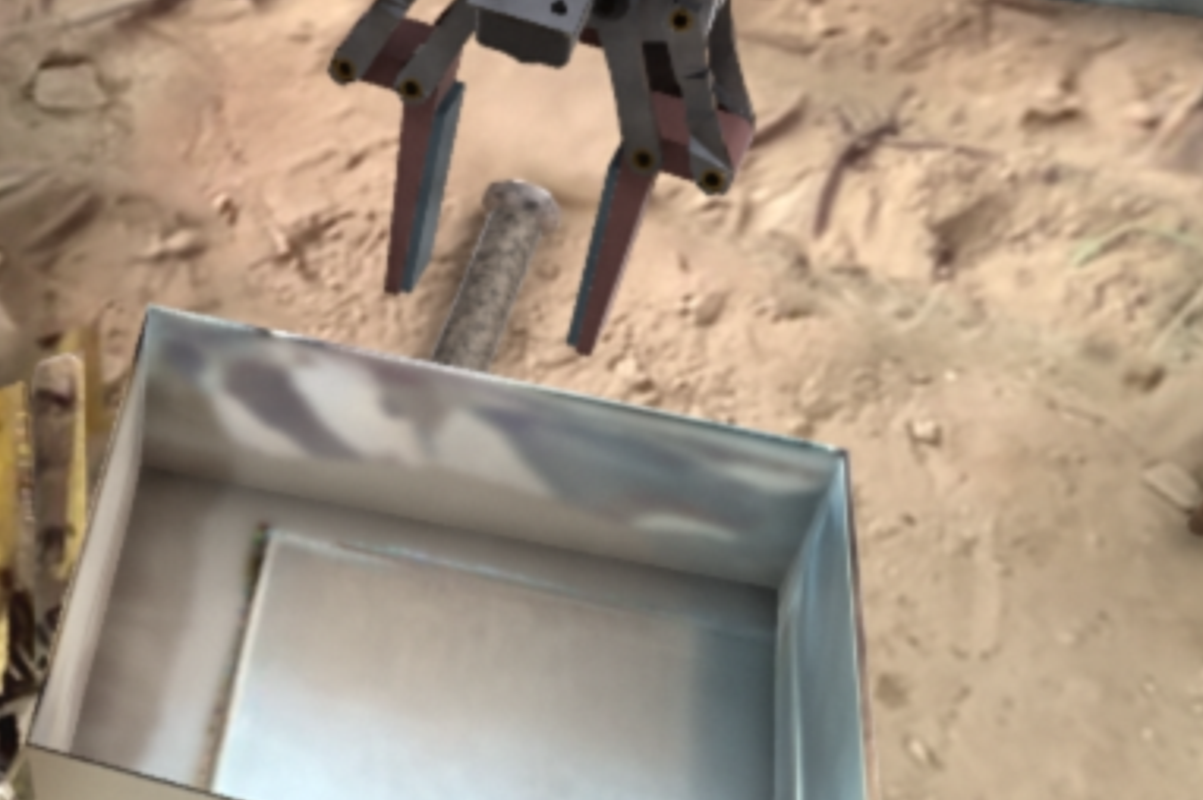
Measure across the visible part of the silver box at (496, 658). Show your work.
Actual size: about 18.1 cm
Edges: (79, 546), (875, 761)
Size in pixels = sqrt((875 - 79)^2 + (761 - 546)^2) = 825 px
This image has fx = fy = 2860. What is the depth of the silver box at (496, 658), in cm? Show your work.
Distance = focal length * actual size / size in pixels = 2860 * 18.1 / 825 = 62.7 cm
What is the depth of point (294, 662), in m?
0.672
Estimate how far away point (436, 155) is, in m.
0.766
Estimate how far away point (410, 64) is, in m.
0.747
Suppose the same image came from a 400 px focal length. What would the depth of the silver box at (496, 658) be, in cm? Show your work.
Distance = focal length * actual size / size in pixels = 400 * 18.1 / 825 = 8.8 cm
